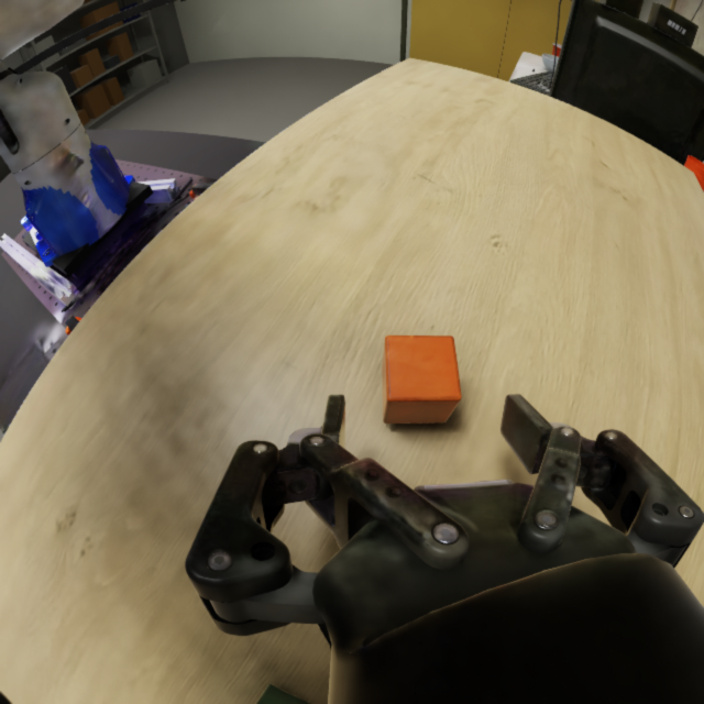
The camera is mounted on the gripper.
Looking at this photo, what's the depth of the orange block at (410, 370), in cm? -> 18.4 cm
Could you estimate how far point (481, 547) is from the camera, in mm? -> 72 mm
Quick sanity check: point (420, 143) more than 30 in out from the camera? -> no
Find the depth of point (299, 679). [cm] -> 13.8 cm
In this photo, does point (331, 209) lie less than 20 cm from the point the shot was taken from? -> no
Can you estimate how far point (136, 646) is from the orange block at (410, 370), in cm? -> 24.4 cm
